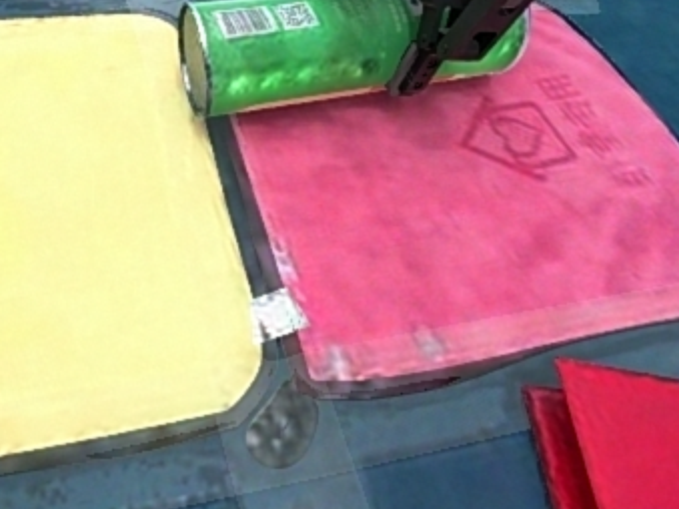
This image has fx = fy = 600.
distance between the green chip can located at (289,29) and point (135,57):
11.8 centimetres.
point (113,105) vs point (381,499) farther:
Point (113,105).
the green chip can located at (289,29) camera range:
32.5 centimetres.
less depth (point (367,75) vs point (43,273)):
Point (43,273).
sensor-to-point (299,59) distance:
33.1 centimetres.
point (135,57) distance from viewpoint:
37.4 centimetres.
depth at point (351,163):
36.9 centimetres.
